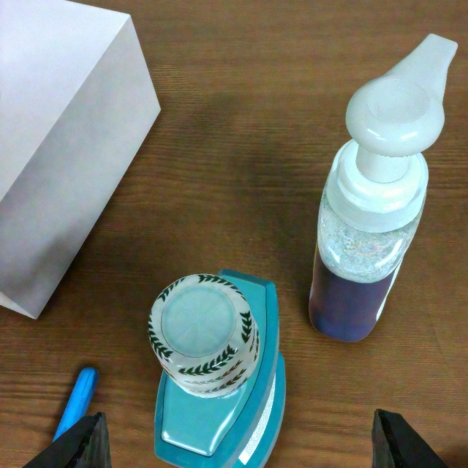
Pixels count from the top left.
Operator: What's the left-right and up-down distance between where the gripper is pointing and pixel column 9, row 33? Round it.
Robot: Left 0.16 meters; up 0.07 meters.
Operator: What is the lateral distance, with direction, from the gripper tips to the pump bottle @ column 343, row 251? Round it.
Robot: Right 0.04 meters.
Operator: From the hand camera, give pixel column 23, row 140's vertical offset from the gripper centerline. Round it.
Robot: Up 0.01 meters.
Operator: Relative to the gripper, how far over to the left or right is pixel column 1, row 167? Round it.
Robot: Left 0.14 meters.
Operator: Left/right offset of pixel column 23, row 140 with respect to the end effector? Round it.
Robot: Left 0.13 meters.
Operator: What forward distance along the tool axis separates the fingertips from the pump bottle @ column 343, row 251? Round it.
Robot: Approximately 0.14 meters.
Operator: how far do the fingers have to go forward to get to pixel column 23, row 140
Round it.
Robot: Approximately 0.22 meters.
